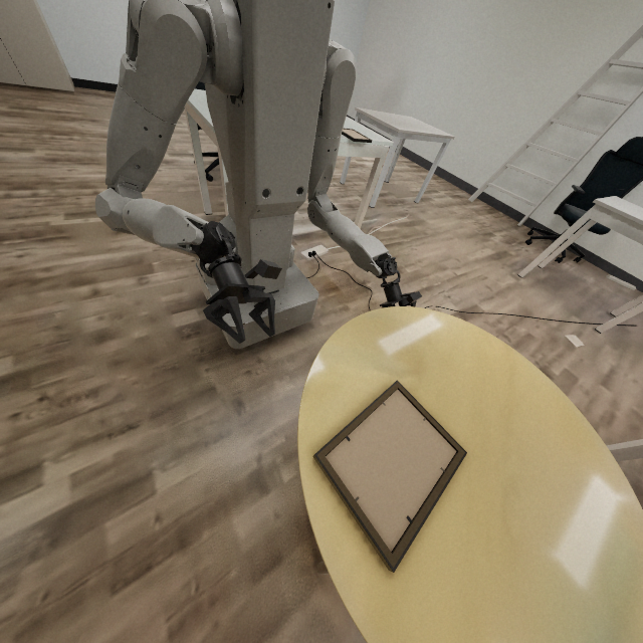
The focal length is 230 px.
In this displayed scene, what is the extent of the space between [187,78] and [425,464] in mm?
896

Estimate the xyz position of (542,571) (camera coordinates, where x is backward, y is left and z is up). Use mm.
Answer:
(-311, -300, -339)

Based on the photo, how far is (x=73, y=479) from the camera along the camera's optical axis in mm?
784

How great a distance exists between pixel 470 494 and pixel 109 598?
1.027 meters

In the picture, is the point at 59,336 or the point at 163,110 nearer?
the point at 163,110

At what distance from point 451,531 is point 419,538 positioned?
0.167 feet

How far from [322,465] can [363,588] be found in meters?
0.131

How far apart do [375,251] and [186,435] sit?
103.6 cm

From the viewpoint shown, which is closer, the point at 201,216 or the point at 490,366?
the point at 490,366

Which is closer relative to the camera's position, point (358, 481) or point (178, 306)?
point (358, 481)

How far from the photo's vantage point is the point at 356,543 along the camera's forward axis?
29.1cm

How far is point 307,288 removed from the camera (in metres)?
1.238

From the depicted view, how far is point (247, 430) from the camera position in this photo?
3.229 ft

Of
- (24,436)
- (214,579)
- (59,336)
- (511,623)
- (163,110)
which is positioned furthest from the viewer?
(59,336)

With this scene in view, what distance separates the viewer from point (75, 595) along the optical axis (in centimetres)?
64.2

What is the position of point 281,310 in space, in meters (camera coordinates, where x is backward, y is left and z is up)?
(-1.106, 0.192, 0.051)

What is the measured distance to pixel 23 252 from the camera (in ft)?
4.340

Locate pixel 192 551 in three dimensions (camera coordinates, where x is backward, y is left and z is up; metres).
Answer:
(-0.737, 0.416, -0.740)

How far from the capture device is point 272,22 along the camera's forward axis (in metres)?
0.452

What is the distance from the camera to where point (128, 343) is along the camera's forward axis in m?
1.116

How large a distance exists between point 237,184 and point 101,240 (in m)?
1.377

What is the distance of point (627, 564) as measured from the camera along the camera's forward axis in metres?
0.336

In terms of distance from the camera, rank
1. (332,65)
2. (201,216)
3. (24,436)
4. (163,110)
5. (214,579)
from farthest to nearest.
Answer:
(201,216), (24,436), (214,579), (332,65), (163,110)
